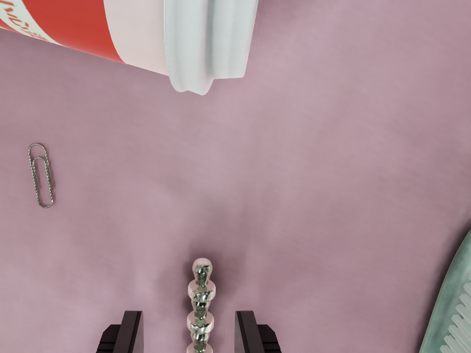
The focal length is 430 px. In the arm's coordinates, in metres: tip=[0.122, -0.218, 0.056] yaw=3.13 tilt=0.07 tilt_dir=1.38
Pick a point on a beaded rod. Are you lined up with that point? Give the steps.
Beaded rod: pixel (202, 327)
Going straight down, the gripper lands at: (189, 301)
Offset right in the image ≈ 0.005 m
Offset up in the image ≈ -0.004 m
Image right, in the arm's axes = (cos(yaw), sin(yaw)) = (cos(3.13), sin(3.13)) = (-1.000, 0.012)
Image up, in the arm's axes = (-sin(yaw), cos(yaw)) = (-0.012, -1.000)
Move = offset right * image right + offset up * image up = 0.005 * (-1.000, 0.012) + (-0.004) * (-0.012, -1.000) = (-0.005, 0.004) m
New position = tip + move = (0.122, -0.218) + (-0.005, 0.004) = (0.117, -0.214) m
Length of the move = sqrt((-0.005)^2 + 0.004^2) = 0.006 m
Lined up (within 0.02 m)? 0.006 < 0.02, so yes
